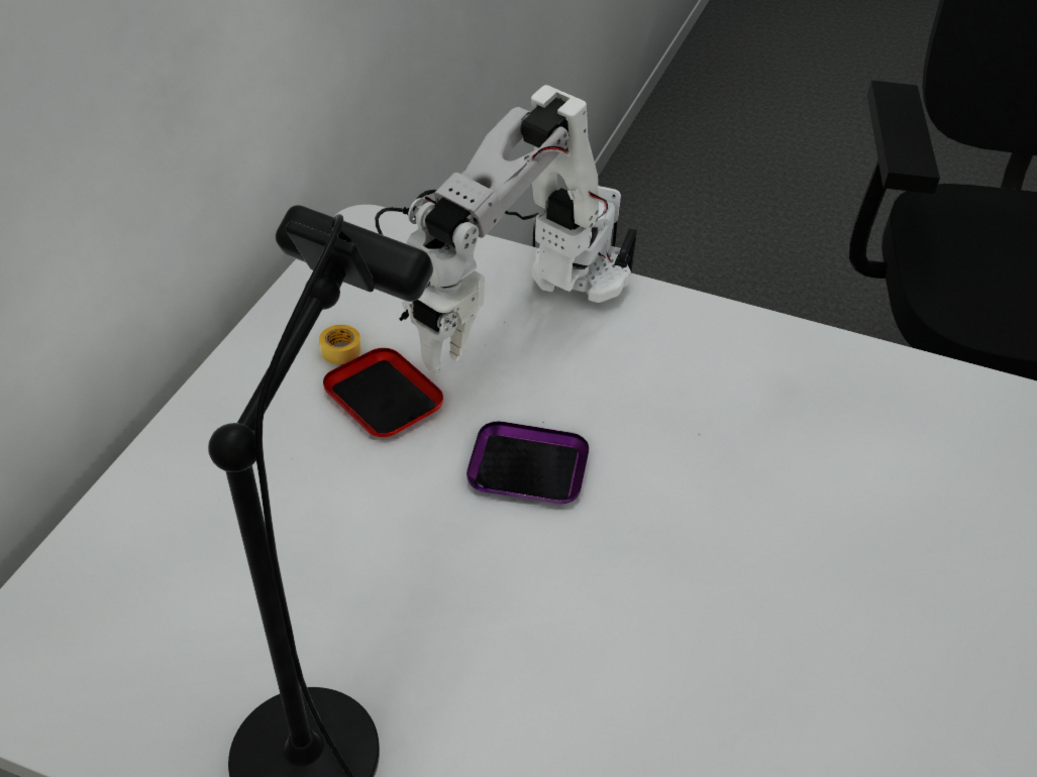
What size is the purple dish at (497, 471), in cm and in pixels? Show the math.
True span ~ 10.8 cm
Edge pixels: (472, 453), (584, 471)
Apparent span = sqrt((584 - 472)**2 + (471 - 453)**2) = 113 px
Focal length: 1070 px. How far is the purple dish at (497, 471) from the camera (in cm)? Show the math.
Depth = focal length * true span / apparent span = 1070 * 10.8 / 113 = 102.3 cm
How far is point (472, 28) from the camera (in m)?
1.63
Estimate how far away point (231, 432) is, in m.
0.54
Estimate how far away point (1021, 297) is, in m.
1.64
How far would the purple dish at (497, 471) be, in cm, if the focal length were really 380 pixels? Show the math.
Depth = focal length * true span / apparent span = 380 * 10.8 / 113 = 36.3 cm
